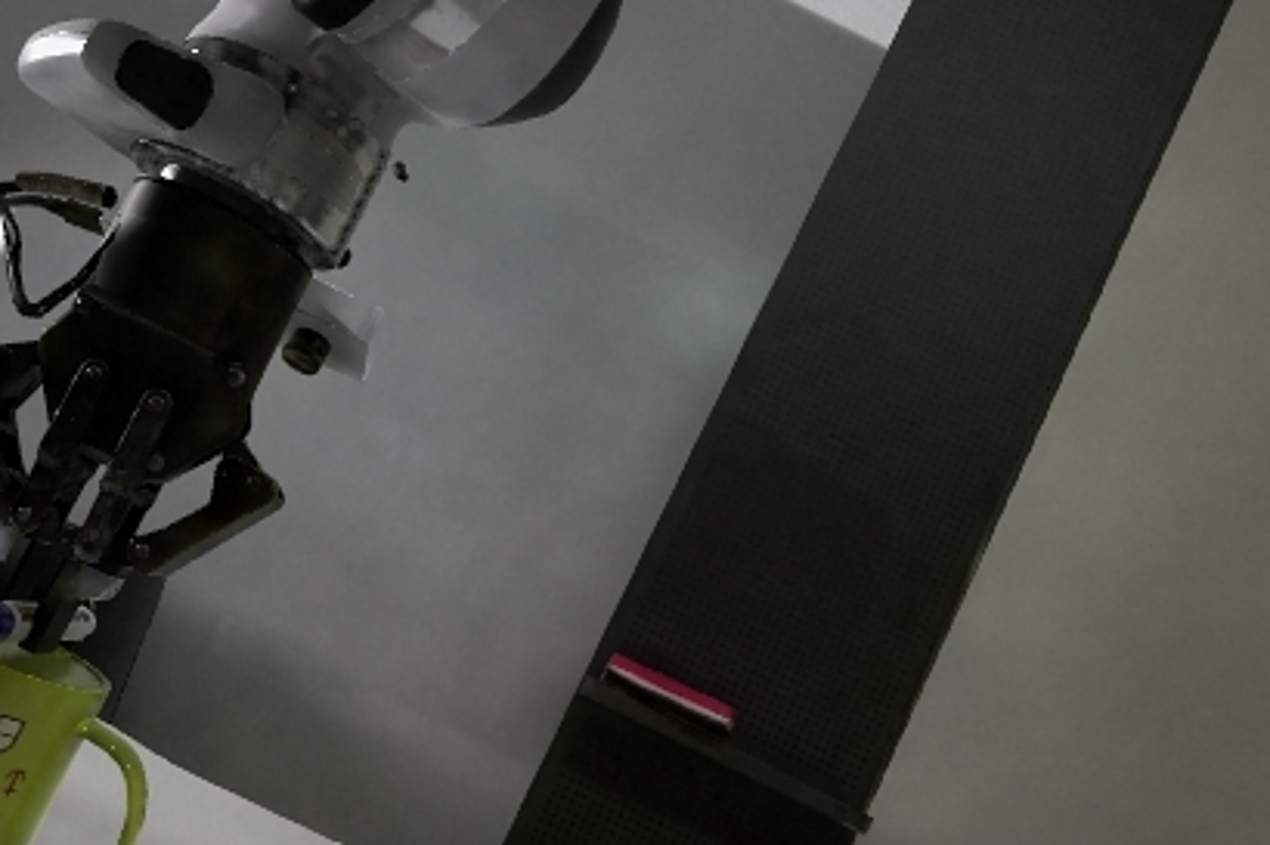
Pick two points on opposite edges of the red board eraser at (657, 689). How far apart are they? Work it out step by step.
Actual size ≈ 13.4 cm
Edge pixels: (607, 664), (732, 727)
Size in pixels = √((732 − 607)² + (727 − 664)²) = 140 px
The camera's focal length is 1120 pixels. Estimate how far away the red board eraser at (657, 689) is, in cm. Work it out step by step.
Depth = focal length × actual size / size in pixels = 1120 × 13.4 / 140 = 107.2 cm
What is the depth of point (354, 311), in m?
0.497
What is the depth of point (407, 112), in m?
0.424
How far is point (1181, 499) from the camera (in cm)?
117.7
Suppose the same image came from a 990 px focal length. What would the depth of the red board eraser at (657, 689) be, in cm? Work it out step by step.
Depth = focal length × actual size / size in pixels = 990 × 13.4 / 140 = 94.8 cm
